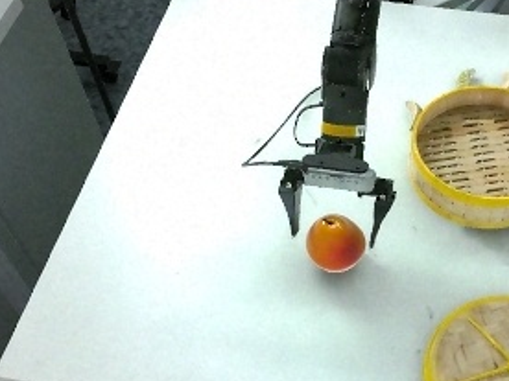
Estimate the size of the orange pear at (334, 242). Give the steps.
Actual size: about 7.7 cm
Edge pixels: (314, 222), (355, 263)
Size in pixels = sqrt((355 - 314)^2 + (263 - 222)^2) = 58 px
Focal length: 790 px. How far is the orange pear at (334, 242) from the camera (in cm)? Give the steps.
Depth = focal length * actual size / size in pixels = 790 * 7.7 / 58 = 104.9 cm
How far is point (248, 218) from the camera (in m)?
1.136
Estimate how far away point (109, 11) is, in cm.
253.0
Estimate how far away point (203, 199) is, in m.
1.156
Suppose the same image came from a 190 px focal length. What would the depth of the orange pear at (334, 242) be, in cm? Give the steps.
Depth = focal length * actual size / size in pixels = 190 * 7.7 / 58 = 25.2 cm
